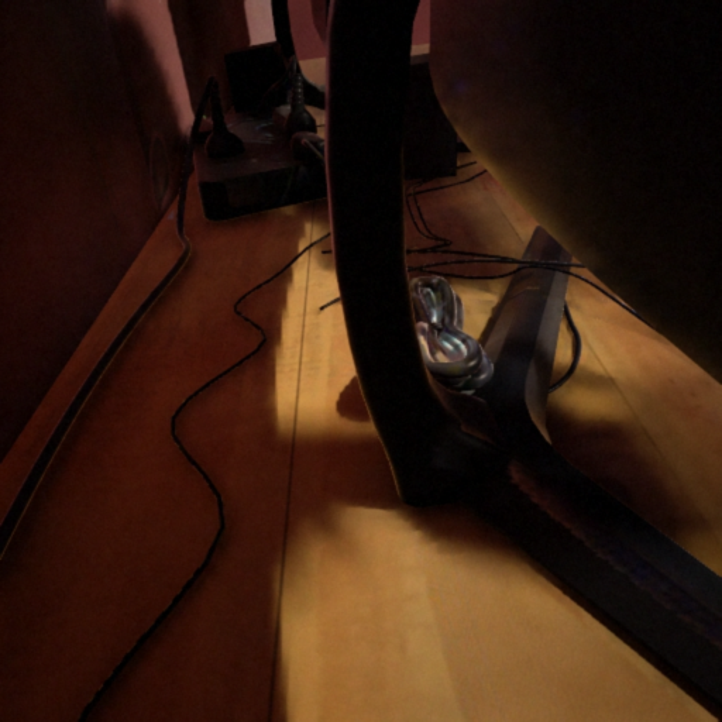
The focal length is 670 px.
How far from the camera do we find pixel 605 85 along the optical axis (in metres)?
0.14

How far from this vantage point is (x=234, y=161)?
0.62 metres

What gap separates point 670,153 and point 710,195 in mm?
14

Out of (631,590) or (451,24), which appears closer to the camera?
(631,590)

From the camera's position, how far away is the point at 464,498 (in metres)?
0.26

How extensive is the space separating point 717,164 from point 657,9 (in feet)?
0.11

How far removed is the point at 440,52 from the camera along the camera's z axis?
32.2 centimetres

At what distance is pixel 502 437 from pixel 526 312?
114mm

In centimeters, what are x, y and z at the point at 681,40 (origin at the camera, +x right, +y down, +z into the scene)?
(5.7, -5.7, 11.8)

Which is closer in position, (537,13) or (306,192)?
(537,13)

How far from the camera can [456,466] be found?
0.25 m

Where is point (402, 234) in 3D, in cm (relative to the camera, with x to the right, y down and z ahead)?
(1.3, -4.1, 21.4)

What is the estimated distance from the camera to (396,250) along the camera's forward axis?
214mm

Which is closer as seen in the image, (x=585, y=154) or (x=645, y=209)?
(x=645, y=209)

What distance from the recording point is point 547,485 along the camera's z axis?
0.24m

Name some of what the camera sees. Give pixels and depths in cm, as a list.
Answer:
- black power strip [282,167]: 58.8 cm
- mouse cord [129,653]: 21.7 cm
- curved monitor [539,490]: 24.1 cm

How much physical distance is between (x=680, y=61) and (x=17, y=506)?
0.27 meters

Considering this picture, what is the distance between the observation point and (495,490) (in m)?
0.25
